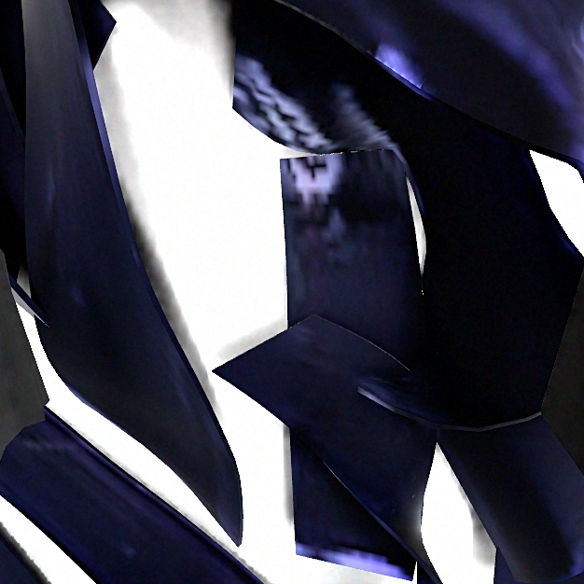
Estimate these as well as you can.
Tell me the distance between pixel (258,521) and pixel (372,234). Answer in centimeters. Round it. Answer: The Euclidean distance from pixel (258,521) to pixel (372,234) measures 11 cm.
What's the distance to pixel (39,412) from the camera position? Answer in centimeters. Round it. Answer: The distance between the lens and pixel (39,412) is 7 cm.
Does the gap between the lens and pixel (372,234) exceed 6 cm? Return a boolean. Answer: true
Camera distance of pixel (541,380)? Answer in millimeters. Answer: Relative to the camera, pixel (541,380) sits at a depth of 120 mm.
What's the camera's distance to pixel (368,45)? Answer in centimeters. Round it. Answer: From the viewpoint of this photo, pixel (368,45) is 7 cm away.
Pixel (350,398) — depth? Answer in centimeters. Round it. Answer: In camera coordinates, pixel (350,398) has a depth of 15 cm.
